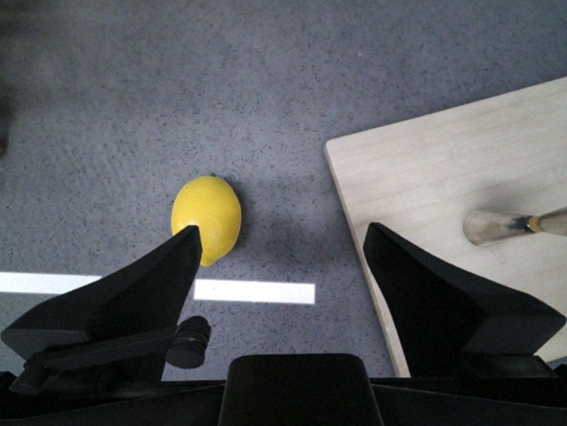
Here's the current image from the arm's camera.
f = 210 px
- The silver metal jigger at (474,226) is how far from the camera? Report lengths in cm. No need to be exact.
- 21 centimeters
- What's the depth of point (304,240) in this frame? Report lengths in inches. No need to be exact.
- 9 inches
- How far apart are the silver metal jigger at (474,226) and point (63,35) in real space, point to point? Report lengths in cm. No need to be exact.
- 55 centimeters
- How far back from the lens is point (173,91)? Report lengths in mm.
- 266 millimeters
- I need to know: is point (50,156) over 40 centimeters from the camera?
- nope
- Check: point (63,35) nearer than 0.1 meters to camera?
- nope
